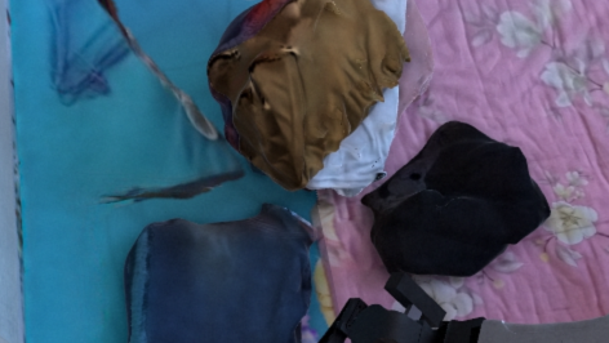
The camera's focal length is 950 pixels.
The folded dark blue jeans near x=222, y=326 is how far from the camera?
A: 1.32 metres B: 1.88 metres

A

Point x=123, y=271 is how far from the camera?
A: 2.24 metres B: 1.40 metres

B

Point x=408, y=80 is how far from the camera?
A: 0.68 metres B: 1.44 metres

B

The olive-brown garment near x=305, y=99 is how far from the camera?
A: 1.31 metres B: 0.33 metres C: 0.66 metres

A

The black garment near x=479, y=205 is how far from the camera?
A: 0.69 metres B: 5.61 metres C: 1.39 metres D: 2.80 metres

C

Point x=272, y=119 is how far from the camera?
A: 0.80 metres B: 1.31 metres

B

